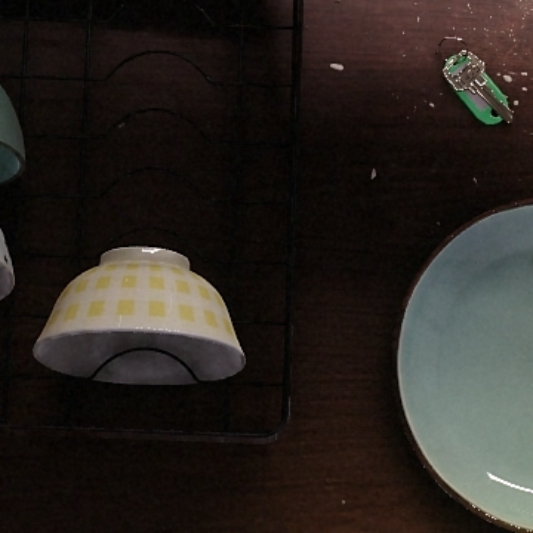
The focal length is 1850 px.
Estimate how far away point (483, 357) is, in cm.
109.4
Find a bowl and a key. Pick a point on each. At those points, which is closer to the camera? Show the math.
Bowl: pixel (82, 323), depth ≈ 97.7 cm
Key: pixel (480, 99), depth ≈ 112.3 cm
Comparison: 97.7 < 112.3
Closer: bowl
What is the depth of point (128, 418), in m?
1.08
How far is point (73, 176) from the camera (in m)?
1.10
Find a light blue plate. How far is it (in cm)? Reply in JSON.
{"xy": [508, 406], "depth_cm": 109.1}
